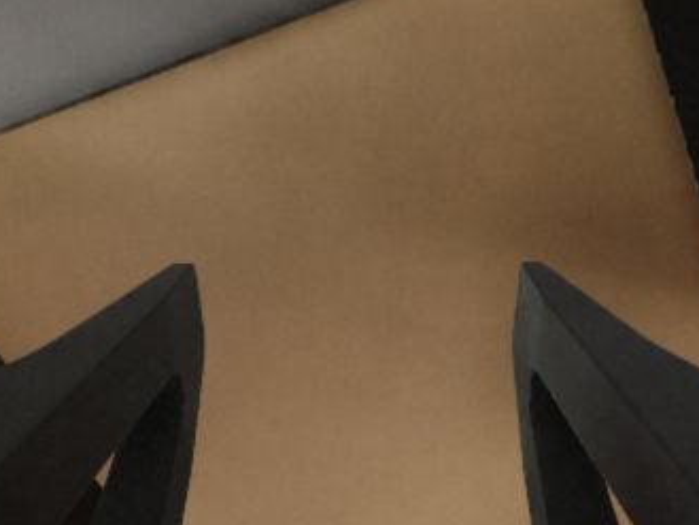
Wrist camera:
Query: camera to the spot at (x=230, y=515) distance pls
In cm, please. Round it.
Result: roughly 35 centimeters
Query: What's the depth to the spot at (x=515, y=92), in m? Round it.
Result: roughly 0.25 meters
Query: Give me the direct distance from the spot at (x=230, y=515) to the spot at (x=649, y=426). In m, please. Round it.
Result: roughly 0.30 meters
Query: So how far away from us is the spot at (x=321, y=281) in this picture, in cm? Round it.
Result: roughly 29 centimeters
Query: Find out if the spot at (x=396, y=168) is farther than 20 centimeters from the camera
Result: yes
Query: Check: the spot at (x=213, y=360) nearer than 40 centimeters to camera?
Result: yes
